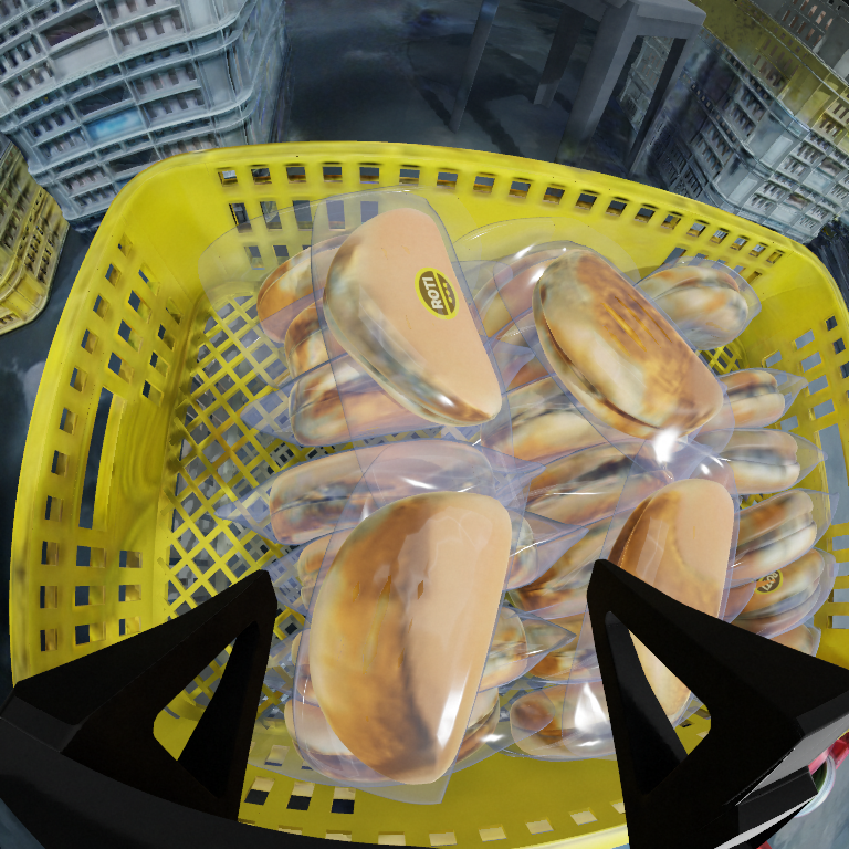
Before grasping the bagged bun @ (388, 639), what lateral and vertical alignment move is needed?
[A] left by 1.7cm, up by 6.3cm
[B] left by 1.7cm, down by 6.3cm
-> B
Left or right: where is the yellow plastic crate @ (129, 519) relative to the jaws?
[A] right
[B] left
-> B
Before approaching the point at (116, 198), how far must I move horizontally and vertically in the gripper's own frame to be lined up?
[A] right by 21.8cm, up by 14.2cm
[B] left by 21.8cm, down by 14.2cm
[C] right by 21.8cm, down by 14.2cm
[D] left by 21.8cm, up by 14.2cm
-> D
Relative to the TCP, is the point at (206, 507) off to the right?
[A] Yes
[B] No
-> B
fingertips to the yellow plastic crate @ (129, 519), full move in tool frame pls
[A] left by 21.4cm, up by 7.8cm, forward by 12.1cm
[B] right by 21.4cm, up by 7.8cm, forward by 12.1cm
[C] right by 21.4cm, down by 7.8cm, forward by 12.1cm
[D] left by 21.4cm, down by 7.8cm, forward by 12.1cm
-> D
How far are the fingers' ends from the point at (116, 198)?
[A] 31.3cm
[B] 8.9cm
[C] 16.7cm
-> A
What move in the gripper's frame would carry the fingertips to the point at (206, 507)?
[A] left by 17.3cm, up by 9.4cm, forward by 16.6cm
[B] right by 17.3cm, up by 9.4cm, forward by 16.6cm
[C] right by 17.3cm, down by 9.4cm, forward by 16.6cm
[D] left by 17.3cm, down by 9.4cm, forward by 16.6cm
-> D
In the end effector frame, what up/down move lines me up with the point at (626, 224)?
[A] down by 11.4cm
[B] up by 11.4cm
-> B
